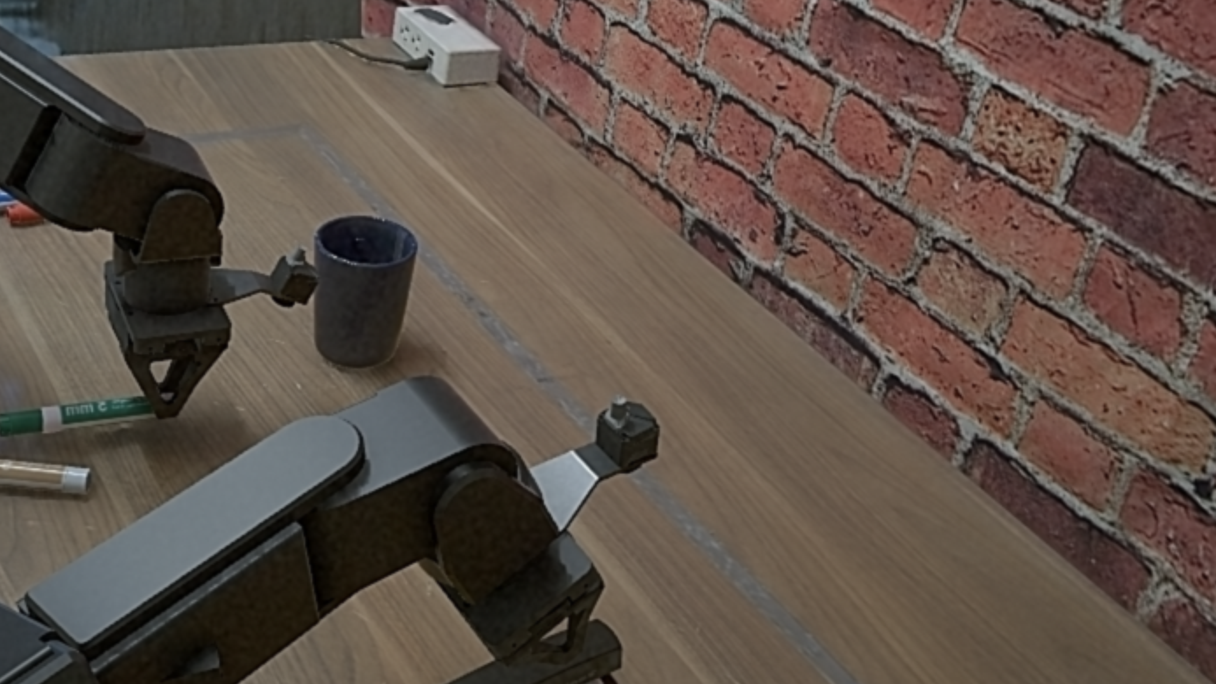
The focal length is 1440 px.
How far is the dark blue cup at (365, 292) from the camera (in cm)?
116.7
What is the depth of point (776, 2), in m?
1.318
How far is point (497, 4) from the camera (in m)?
1.736
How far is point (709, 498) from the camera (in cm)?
111.5
